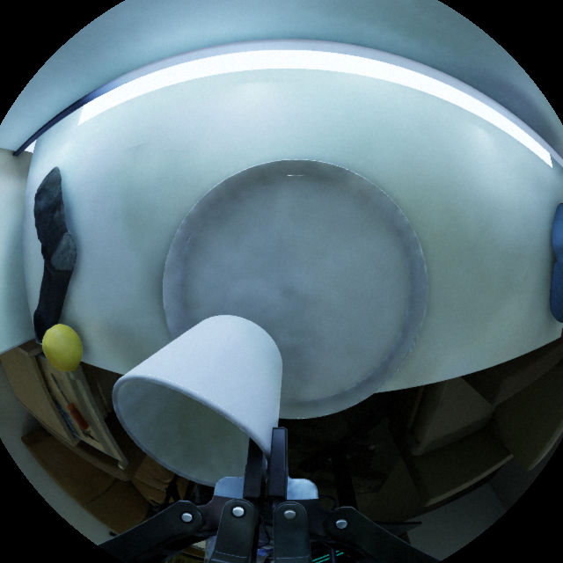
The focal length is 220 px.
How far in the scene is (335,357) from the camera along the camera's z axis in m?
0.217

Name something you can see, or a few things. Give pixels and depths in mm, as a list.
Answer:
- plate (278, 226): 197 mm
- yellow lemon (63, 343): 191 mm
- dark sock (55, 250): 187 mm
- white mug (196, 387): 74 mm

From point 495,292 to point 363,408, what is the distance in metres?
1.186

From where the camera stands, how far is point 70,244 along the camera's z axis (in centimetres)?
20.0

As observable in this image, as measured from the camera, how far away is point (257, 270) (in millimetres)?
204

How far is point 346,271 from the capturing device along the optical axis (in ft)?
0.663

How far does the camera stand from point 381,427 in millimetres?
1142

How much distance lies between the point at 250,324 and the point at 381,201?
0.158m

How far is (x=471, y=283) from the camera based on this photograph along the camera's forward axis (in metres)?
0.206

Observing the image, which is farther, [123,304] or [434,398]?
[434,398]

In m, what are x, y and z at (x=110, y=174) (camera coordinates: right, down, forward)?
(-0.214, -0.134, 0.197)

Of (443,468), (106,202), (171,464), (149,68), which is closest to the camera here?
(171,464)

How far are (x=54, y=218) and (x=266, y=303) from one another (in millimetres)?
315

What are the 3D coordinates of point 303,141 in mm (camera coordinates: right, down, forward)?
(21, -139, 189)

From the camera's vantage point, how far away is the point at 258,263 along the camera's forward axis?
20.3cm

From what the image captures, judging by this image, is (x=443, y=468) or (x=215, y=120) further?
(x=443, y=468)

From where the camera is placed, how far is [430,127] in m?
0.178

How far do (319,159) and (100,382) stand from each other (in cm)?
99.7
